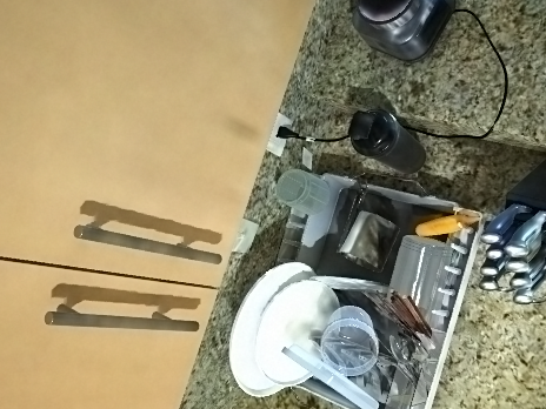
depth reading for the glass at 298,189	49 inches
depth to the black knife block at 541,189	39 inches
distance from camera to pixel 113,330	27 inches
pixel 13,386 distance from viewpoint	23 inches
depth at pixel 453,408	46 inches
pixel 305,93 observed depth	53 inches
